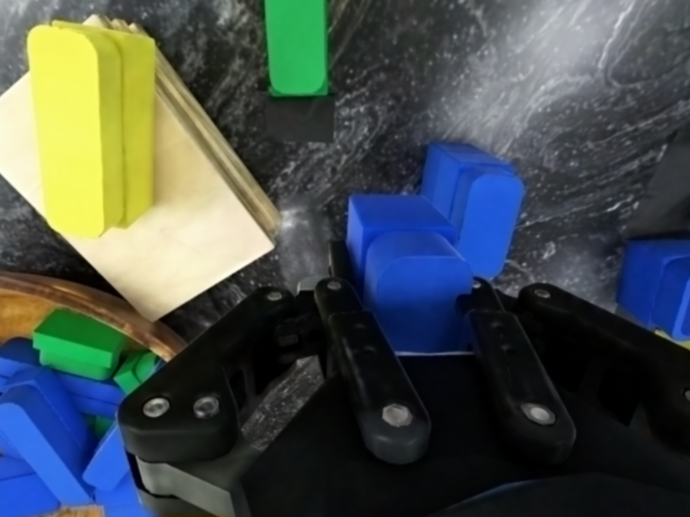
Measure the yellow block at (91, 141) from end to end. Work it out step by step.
Real size ≈ 9.6 cm
Edge pixels: (91, 25), (91, 238)
Size in the image = 238 − 25 = 213 px
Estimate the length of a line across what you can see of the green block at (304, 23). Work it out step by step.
Real size ≈ 2.9 cm
Edge pixels: (266, 24), (326, 23)
Size in the image = √((326 − 266)² + (24 − 23)²) = 60 px
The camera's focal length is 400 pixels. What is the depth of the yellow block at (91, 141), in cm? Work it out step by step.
Distance = focal length × real size ÷ size in the image = 400 × 9.6 ÷ 213 = 18.0 cm
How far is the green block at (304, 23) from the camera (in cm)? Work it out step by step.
Distance = focal length × real size ÷ size in the image = 400 × 2.9 ÷ 60 = 19.3 cm
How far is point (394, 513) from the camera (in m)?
0.062
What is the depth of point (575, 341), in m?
0.118
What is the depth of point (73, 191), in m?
0.188
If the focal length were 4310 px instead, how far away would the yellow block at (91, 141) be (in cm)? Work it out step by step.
Distance = focal length × real size ÷ size in the image = 4310 × 9.6 ÷ 213 = 194.3 cm
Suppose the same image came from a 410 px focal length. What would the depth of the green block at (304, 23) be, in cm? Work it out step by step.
Distance = focal length × real size ÷ size in the image = 410 × 2.9 ÷ 60 = 19.8 cm
